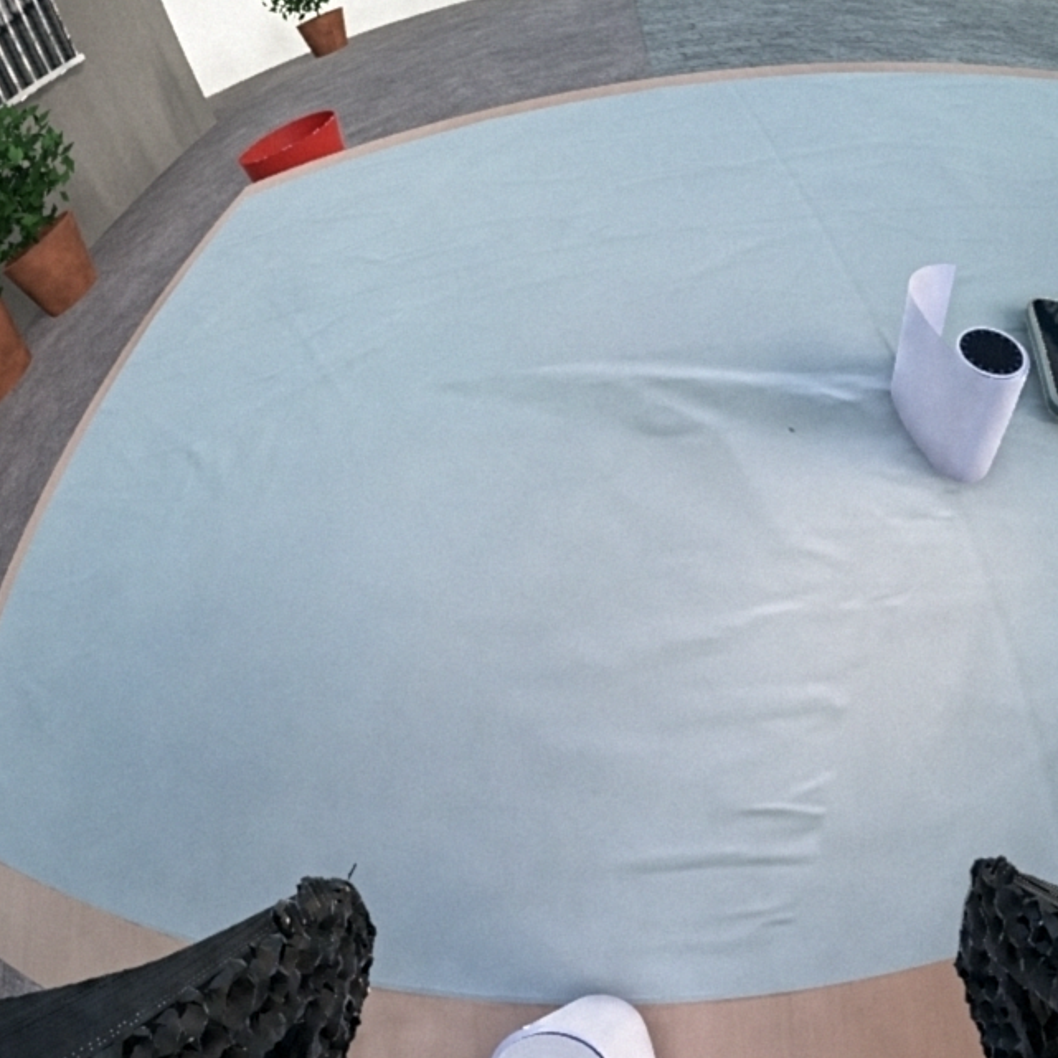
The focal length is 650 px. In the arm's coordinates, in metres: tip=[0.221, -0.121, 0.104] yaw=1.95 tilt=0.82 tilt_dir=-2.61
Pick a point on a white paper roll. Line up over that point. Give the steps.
White paper roll: at (981, 387)
Where the gripper would land: (704, 915)
Gap right in the picture ~ 0.105 m
Gap up in the picture ~ 0.147 m
Picture right, in the arm's axes = (cos(yaw), sin(yaw)) = (cos(1.95), sin(1.95)) = (-0.370, 0.929)
Picture up, in the arm's axes = (-sin(yaw), cos(yaw)) = (-0.929, -0.370)
Move = gap right * picture right + gap up * picture up = 0.105 * (-0.370, 0.929) + 0.147 * (-0.929, -0.370) = (-0.175, 0.043) m
Target = tip + move = (0.221, -0.121) + (-0.175, 0.043) = (0.046, -0.078) m
Distance to move = sqrt((-0.175)**2 + 0.043**2) = 0.180 m
Lined up before moving (within 0.02 m)? 0.180 >= 0.02, so no
